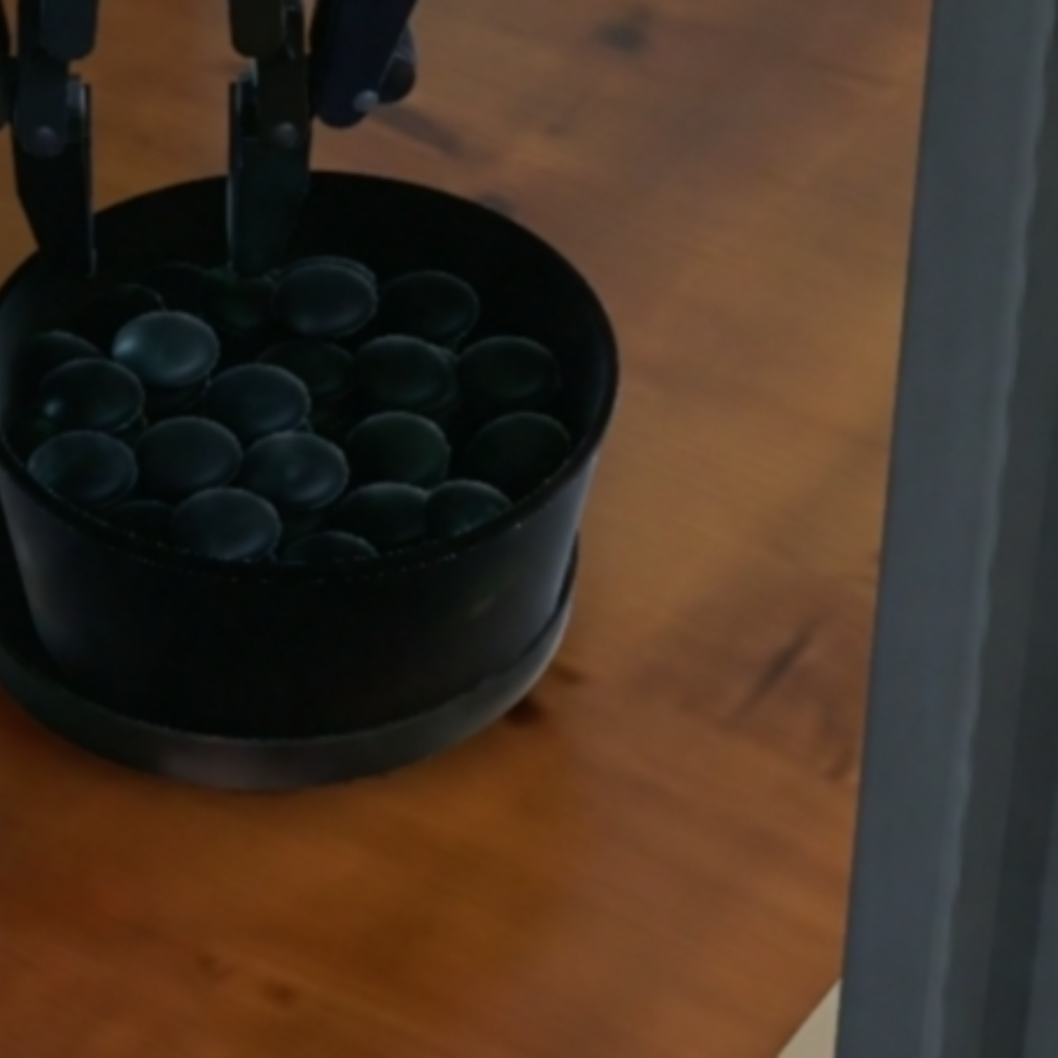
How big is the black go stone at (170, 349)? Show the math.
Physical size: about 2.1 cm
Edge pixels: (111, 349), (218, 349)
Size in pixels = 218 - 111 = 107 px
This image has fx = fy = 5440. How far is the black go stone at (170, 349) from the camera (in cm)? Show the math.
Depth = focal length * physical size / size in pixels = 5440 * 2.1 / 107 = 106.8 cm
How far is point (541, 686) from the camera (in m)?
1.077
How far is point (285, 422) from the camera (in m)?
1.058
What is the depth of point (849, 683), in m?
1.078
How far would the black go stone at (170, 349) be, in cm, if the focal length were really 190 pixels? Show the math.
Depth = focal length * physical size / size in pixels = 190 * 2.1 / 107 = 3.7 cm
